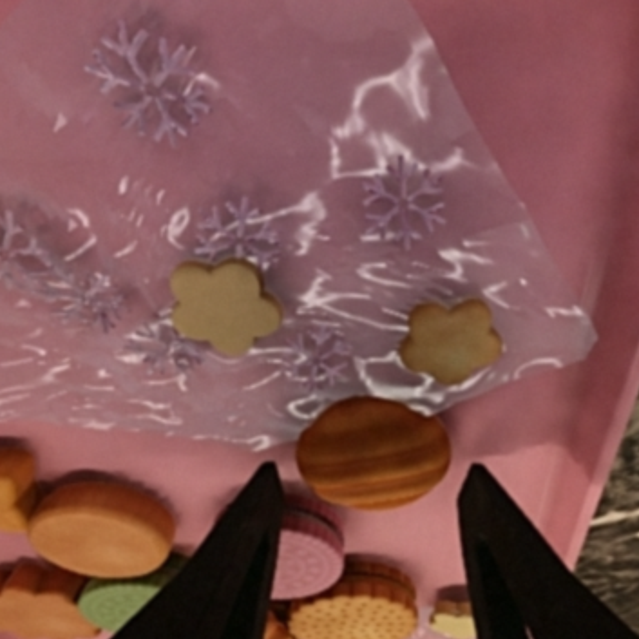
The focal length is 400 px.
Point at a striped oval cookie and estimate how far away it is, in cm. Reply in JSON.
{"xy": [355, 435], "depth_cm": 9.2}
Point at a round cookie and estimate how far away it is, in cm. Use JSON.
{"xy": [71, 522], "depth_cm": 10.5}
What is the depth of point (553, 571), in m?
0.065
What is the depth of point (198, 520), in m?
0.122
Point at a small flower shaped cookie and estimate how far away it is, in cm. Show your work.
Position in the image: (435, 332)
Endpoints: (398, 348), (501, 337)
Apparent size = sqrt((501 - 398)**2 + (348 - 337)**2) = 104 px
Physical size ~ 2.1 cm
Depth = focal length * physical size / apparent size = 400 * 2.1 / 104 = 8.1 cm
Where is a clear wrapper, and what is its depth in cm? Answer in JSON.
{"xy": [212, 171], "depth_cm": 6.4}
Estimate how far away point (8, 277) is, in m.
0.072
